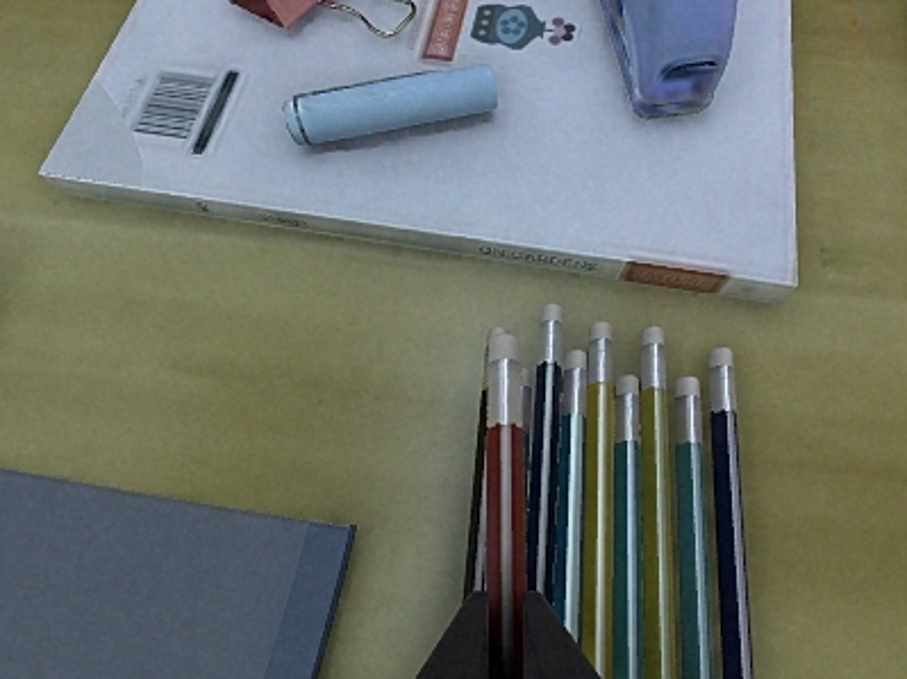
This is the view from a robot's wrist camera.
Which way must you shift to be aligned with the dark blue striped pencil near (719, 382): left or right? right
Quick check: fingertips to the yellow striped pencil near (651, 484), along the approach axis, how far, in millimeters? Just the number. 47
State the distance between the gripper fingertips and the teal striped pencil near (571, 484). Answer in millimeters. Just the number. 50
is it lined up with the yellow striped pencil near (651, 484) within 50 mm or not
Return a boolean. true
How far away from the fingertips is the yellow pencil near (601, 464), in millimeters? Just the number. 56
How far ahead of the fingertips is the dark blue striped pencil near (719, 382), measured along the gripper's pointing direction, in millimeters? Just the number. 63
